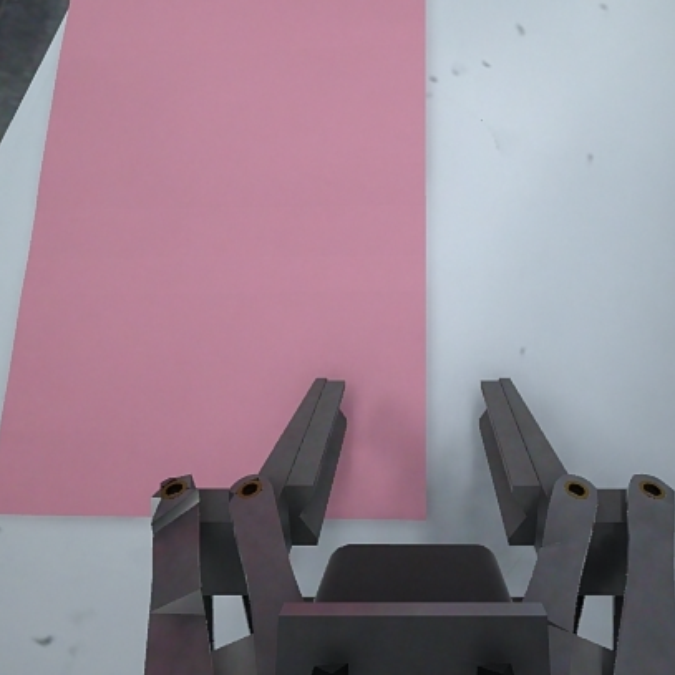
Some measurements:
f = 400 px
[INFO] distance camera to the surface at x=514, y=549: 0.186 m
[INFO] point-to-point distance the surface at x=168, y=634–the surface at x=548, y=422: 0.155 m
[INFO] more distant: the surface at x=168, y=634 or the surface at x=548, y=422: The surface at x=548, y=422
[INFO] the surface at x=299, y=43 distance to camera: 0.205 m
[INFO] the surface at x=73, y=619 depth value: 0.238 m
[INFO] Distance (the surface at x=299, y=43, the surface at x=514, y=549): 0.274 m
